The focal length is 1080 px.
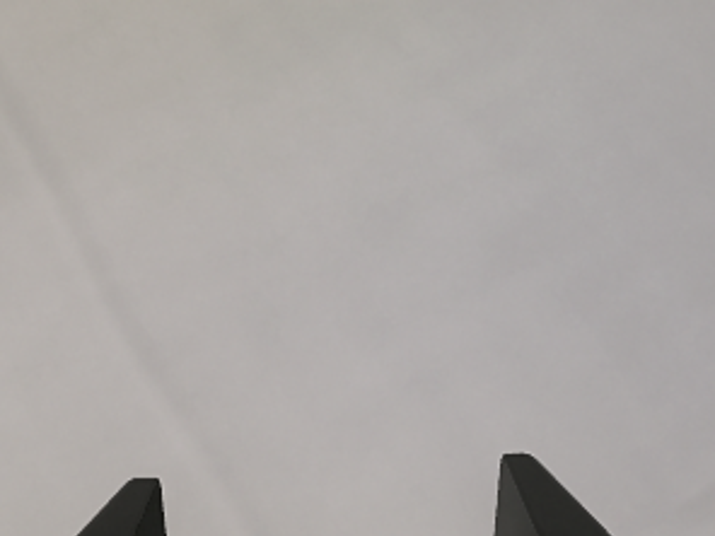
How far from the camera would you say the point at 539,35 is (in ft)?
0.793

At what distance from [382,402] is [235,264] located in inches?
1.56

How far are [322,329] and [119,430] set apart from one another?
0.138 feet

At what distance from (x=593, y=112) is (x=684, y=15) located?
0.120 ft

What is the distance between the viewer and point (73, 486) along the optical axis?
0.192 metres

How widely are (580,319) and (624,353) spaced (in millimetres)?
10

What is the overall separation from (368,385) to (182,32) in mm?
91

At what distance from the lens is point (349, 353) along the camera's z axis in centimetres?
20.6

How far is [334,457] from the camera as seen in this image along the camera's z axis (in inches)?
7.76

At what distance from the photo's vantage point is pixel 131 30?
0.772 ft

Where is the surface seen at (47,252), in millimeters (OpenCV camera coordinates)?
(-61, -3, 211)

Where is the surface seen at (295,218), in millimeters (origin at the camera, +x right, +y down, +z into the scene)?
(-12, -10, 218)

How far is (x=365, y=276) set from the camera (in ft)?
0.699

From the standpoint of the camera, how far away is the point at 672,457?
0.201m

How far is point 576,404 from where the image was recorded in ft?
0.671

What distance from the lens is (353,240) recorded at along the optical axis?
0.710 ft

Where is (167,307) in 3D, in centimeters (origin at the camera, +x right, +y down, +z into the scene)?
(-3.6, 0.8, 20.8)

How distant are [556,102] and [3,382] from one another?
0.127 m
